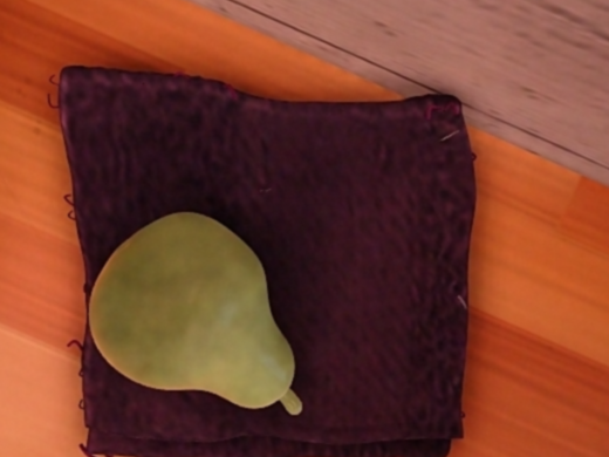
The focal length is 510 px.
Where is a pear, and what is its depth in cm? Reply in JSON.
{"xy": [148, 300], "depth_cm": 9.5}
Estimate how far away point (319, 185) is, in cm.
13.4
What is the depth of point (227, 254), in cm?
10.1
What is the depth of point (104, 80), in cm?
13.1
